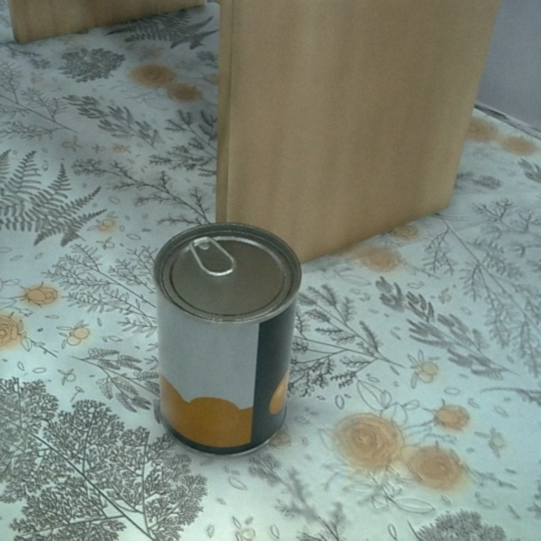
[INFO] the tin can at (206, 355) depth (from camera): 42.5 cm.
[INFO] the surface at (308, 36) distance to camera: 47.9 cm.
[INFO] Euclidean the tin can at (206, 355)–the surface at (62, 540): 12.3 cm.
[INFO] the surface at (110, 234) distance from viewpoint: 61.7 cm.
